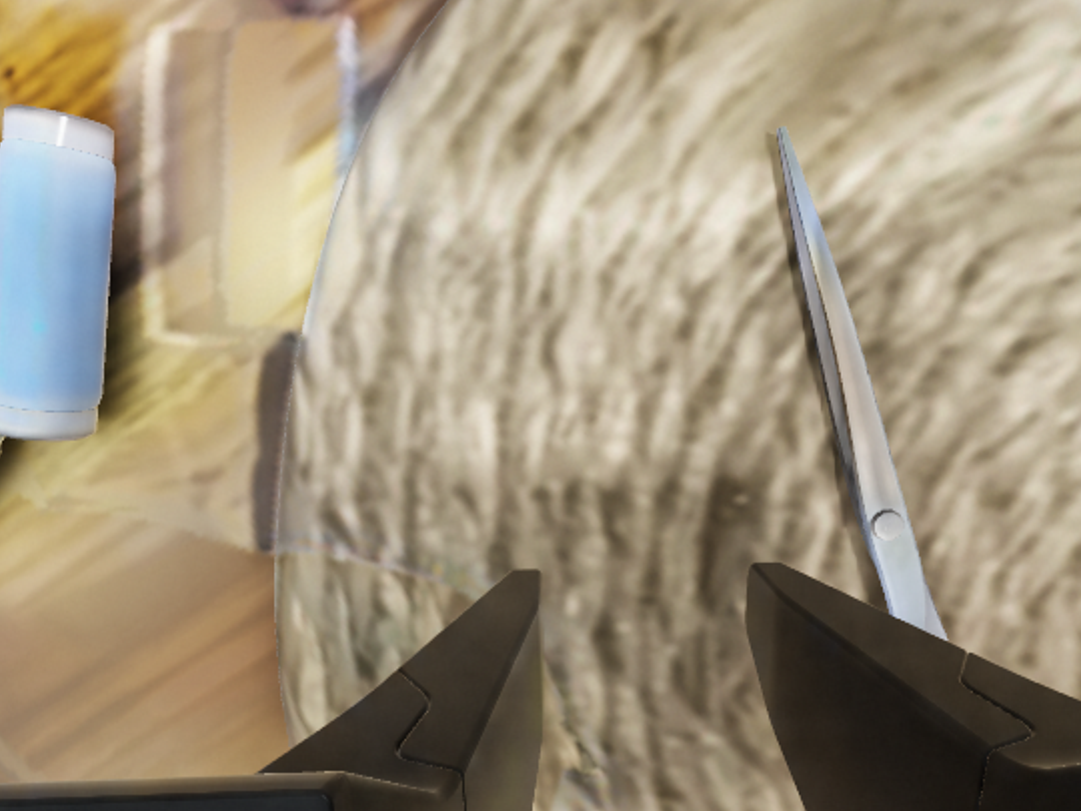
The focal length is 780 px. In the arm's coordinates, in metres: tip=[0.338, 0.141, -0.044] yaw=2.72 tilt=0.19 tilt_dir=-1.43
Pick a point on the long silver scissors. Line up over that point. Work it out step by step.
Long silver scissors: at (875, 461)
Going straight down, the gripper lands at: (642, 540)
Error right in the picture: about 0.038 m
Error up in the picture: about 0.015 m
Picture right, in the arm's axes = (cos(yaw), sin(yaw)) = (cos(2.72), sin(2.72)) = (-0.912, 0.409)
Picture up, in the arm's axes = (-sin(yaw), cos(yaw)) = (-0.409, -0.912)
Move = error right * picture right + error up * picture up = 0.038 * (-0.912, 0.409) + 0.015 * (-0.409, -0.912) = (-0.041, 0.002) m
Goal = tip + move = (0.338, 0.141) + (-0.041, 0.002) = (0.297, 0.143) m
Length of the move = sqrt((-0.041)^2 + 0.002^2) = 0.041 m
Lined up before moving (within 0.02 m)? 0.041 >= 0.02, so no
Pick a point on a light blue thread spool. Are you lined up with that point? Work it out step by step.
Light blue thread spool: at (37, 229)
Going straight down, the gripper lands at: (642, 540)
Error right in the picture: about -0.100 m
Error up in the picture: about 0.056 m
Picture right, in the arm's axes = (cos(yaw), sin(yaw)) = (cos(2.72), sin(2.72)) = (-0.912, 0.409)
Picture up, in the arm's axes = (-sin(yaw), cos(yaw)) = (-0.409, -0.912)
Move = error right * picture right + error up * picture up = -0.100 * (-0.912, 0.409) + 0.056 * (-0.409, -0.912) = (0.068, -0.092) m
Goal = tip + move = (0.338, 0.141) + (0.068, -0.092) = (0.406, 0.049) m
Length of the move = sqrt(0.068^2 + (-0.092)^2) = 0.114 m
Lined up (within 0.02 m)? 0.114 >= 0.02, so no
